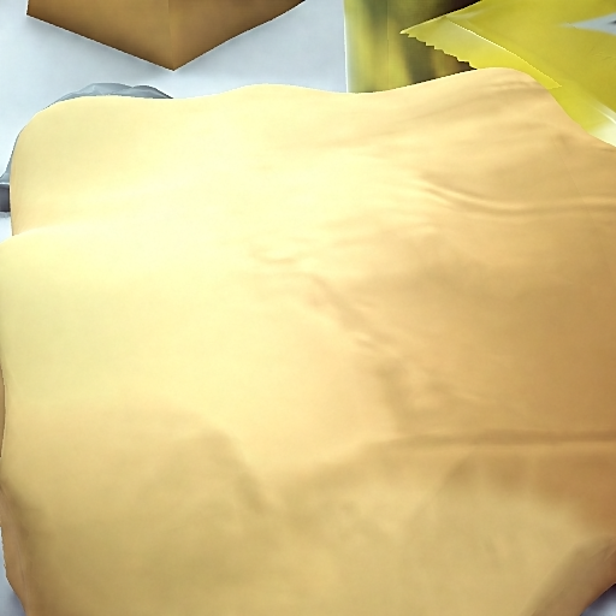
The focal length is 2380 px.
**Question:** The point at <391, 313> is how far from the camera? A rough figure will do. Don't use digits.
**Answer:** Twenty-three inches

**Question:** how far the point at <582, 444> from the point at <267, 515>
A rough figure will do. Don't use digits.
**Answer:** Three inches

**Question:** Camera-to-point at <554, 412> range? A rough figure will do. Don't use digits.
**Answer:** Twenty-three inches

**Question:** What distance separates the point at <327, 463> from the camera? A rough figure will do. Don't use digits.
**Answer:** Twenty-two inches

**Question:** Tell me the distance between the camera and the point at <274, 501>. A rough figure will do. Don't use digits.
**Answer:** Twenty-two inches

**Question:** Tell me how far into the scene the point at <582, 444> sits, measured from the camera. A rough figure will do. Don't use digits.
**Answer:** Twenty-two inches

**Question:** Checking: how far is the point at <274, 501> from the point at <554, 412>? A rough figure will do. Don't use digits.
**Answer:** Three inches

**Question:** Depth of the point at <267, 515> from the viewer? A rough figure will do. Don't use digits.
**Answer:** Twenty-one inches

